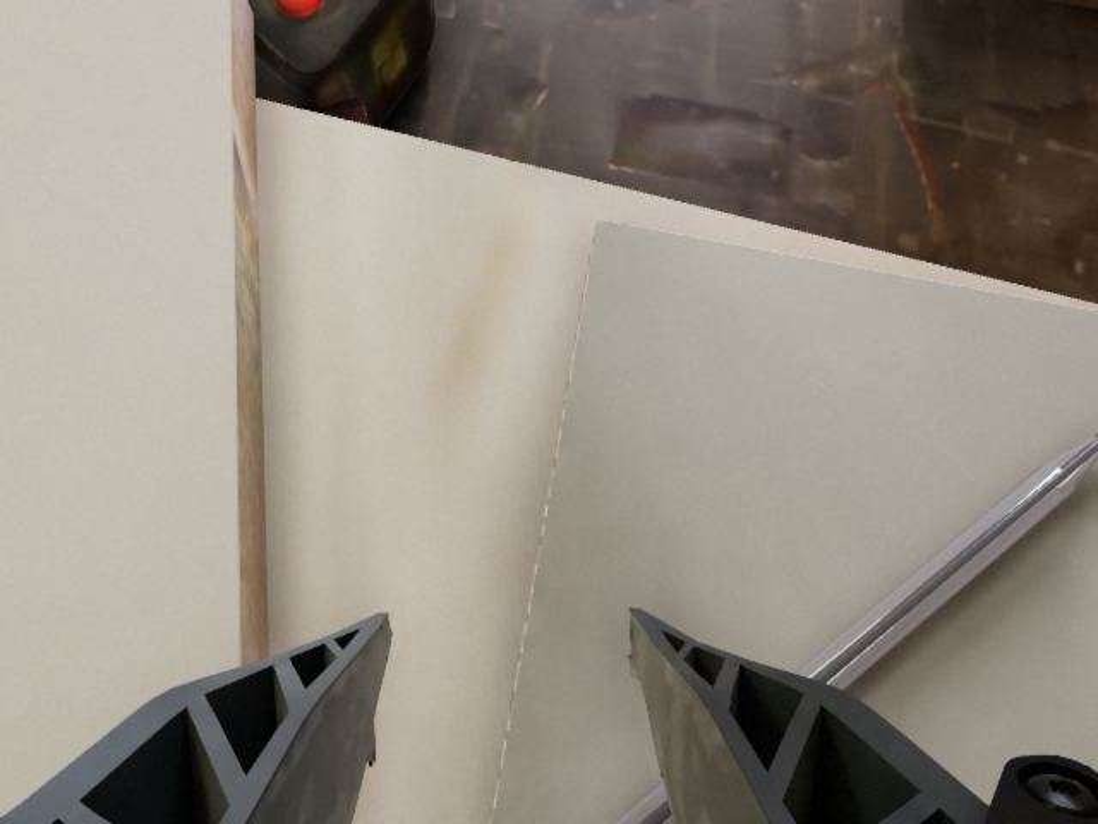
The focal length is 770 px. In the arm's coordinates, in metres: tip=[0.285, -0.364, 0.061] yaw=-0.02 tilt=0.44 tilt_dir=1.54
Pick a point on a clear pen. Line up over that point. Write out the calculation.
Clear pen: pixel (1073, 466)
Going straight down, the gripper lands at: (510, 649)
Error right in the image ≈ 0.111 m
Error up in the image ≈ 0.034 m
Image right, in the arm's axes = (cos(yaw), sin(yaw)) = (cos(-0.02), sin(-0.02)) = (1.000, -0.020)
Image up, in the arm's axes = (-sin(yaw), cos(yaw)) = (0.020, 1.000)
Move = error right * image right + error up * image up = 0.111 * (1.000, -0.020) + 0.034 * (0.020, 1.000) = (0.112, 0.032) m
Target = tip + move = (0.285, -0.364) + (0.112, 0.032) = (0.397, -0.332) m
Length of the move = sqrt(0.112^2 + 0.032^2) = 0.116 m
Lined up to begin with (within 0.02 m)? 0.116 >= 0.02, so no
